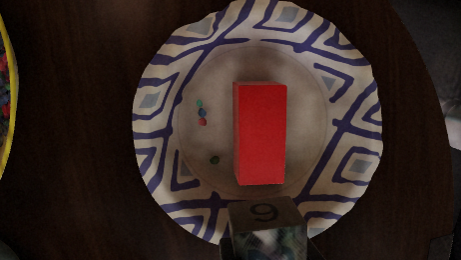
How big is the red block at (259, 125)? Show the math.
Actual span ≈ 6.1 cm
Edge pixels: (259, 81), (259, 185)
Span in the image = 185 - 81 = 104 px
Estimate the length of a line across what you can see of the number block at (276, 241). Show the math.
Actual span ≈ 3.0 cm
Edge pixels: (233, 247), (307, 238)
Span in the image = √((307 - 233)² + (247 - 238)²) = 75 px
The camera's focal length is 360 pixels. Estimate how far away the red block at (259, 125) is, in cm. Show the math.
Distance = focal length · actual span / span in the image = 360 · 6.1 / 104 = 21.1 cm
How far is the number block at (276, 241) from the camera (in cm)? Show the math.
Distance = focal length · actual span / span in the image = 360 · 3.0 / 75 = 14.4 cm
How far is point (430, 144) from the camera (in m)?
0.238
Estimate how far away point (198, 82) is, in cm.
22.1
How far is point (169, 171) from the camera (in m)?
0.215
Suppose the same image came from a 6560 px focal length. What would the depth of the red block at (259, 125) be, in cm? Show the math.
Distance = focal length · actual span / span in the image = 6560 · 6.1 / 104 = 384.8 cm
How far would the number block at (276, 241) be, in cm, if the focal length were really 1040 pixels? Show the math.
Distance = focal length · actual span / span in the image = 1040 · 3.0 / 75 = 41.6 cm
